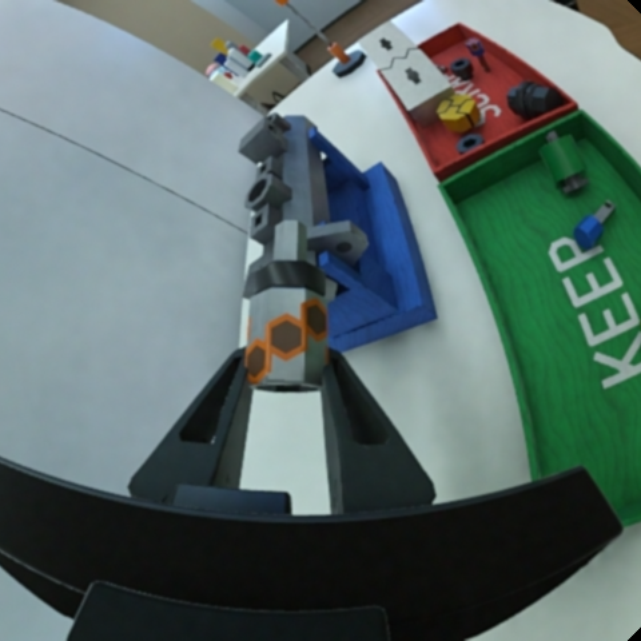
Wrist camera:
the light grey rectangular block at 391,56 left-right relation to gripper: right
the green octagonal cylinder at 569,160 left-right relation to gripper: right
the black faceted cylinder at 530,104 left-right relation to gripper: right
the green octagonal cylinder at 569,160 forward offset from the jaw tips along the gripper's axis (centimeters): 7
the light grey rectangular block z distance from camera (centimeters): 25
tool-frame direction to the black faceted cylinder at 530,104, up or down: up
